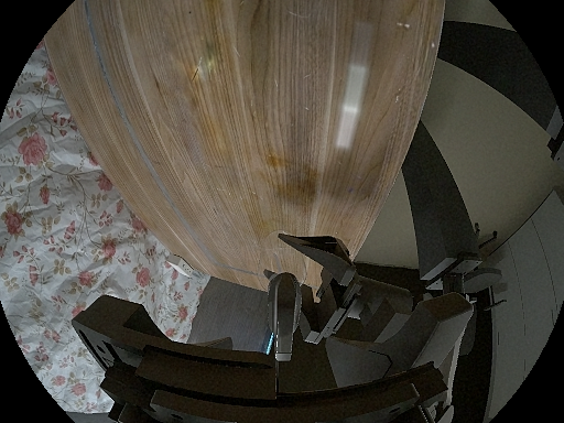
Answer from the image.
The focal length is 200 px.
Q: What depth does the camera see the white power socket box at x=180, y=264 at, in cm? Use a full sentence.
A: Along the camera's viewing axis, the white power socket box at x=180, y=264 is 82.0cm out.
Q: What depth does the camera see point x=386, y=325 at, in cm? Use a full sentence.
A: Along the camera's viewing axis, point x=386, y=325 is 14.0cm out.
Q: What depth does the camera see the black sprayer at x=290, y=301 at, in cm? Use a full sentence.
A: Along the camera's viewing axis, the black sprayer at x=290, y=301 is 15.4cm out.
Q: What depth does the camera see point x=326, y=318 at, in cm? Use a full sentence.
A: Along the camera's viewing axis, point x=326, y=318 is 20.0cm out.
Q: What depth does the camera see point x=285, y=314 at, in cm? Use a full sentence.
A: Along the camera's viewing axis, point x=285, y=314 is 15.1cm out.
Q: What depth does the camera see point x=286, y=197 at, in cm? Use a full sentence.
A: Along the camera's viewing axis, point x=286, y=197 is 34.9cm out.
